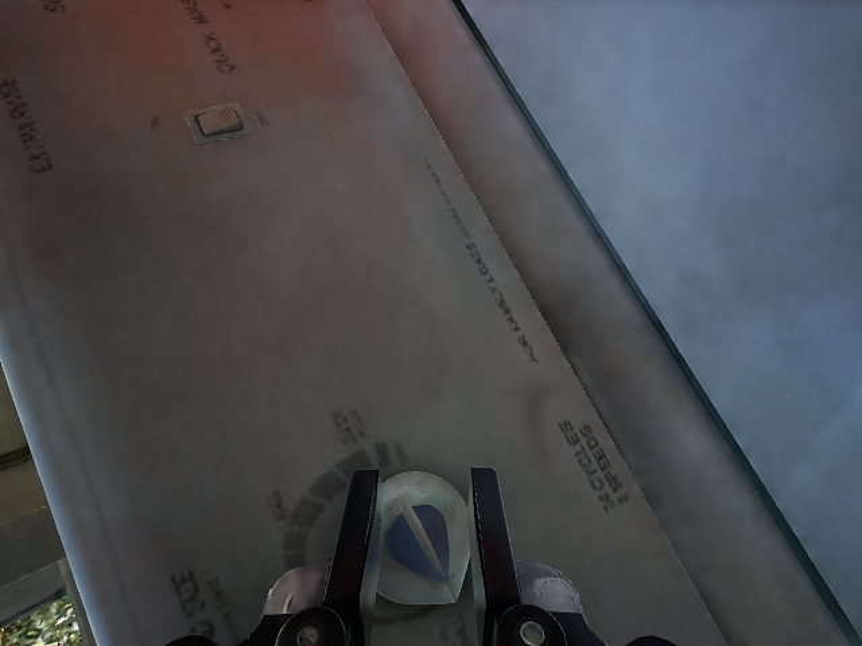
the rocker switch near (212, 123) depth from viewpoint ... 169 mm.
tool tip to pixel (113, 490) ... 91 mm.
fingertip-to-rocker switch near (212, 123) lateral offset ... Left 81 mm.
pixel (565, 55) ahead of fingertips along the gripper's pointing direction ... 103 mm.
